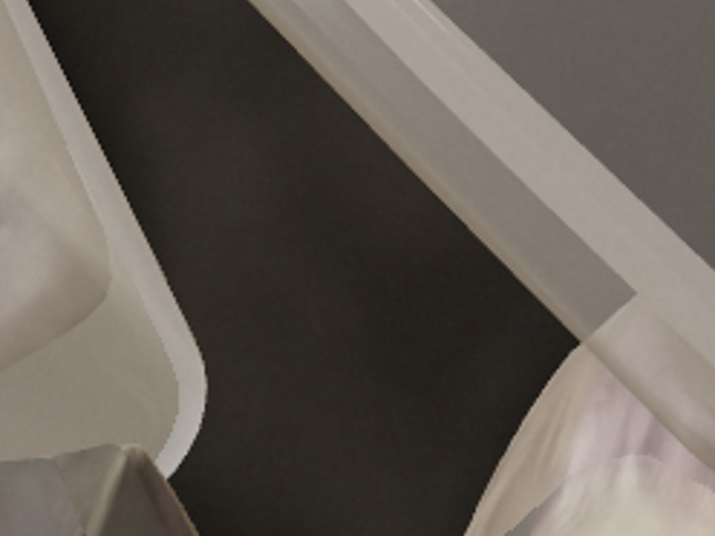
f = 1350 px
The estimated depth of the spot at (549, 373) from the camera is 27.0 cm.
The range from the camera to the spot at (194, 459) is 29.1 cm.
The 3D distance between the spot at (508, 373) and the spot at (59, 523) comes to 9.3 cm.
